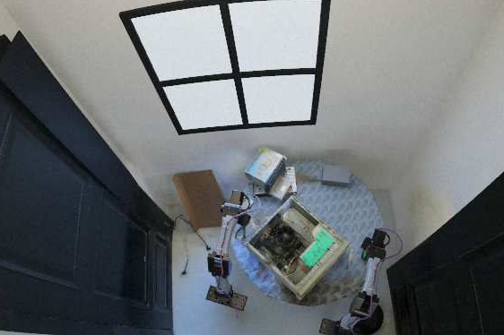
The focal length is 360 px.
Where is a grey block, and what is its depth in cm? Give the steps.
Position in the image: (335, 179)
Opposite edges: (322, 174), (349, 177)
Apparent size = √((349 - 322)² + (177 - 174)²) = 27 px
Physical size ≈ 15.7 cm
Distance = focal length · physical size / apparent size = 360 · 15.7 / 27 = 209.3 cm
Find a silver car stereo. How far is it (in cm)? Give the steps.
Position in the image: (266, 173)
Opposite edges: (255, 183), (276, 152)
Apparent size = √((276 - 255)² + (183 - 152)²) = 37 px
Physical size ≈ 20.8 cm
Distance = focal length · physical size / apparent size = 360 · 20.8 / 37 = 202.4 cm
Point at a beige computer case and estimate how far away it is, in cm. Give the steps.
Position in the image: (331, 244)
Opposite edges: (269, 218), (325, 272)
Apparent size = √((325 - 269)² + (272 - 218)²) = 78 px
Physical size ≈ 39.2 cm
Distance = focal length · physical size / apparent size = 360 · 39.2 / 78 = 180.9 cm
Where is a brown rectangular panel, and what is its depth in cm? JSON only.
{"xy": [196, 195], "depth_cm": 241.7}
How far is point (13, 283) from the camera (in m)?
0.926
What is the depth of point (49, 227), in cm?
116.0
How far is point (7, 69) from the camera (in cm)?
84.4
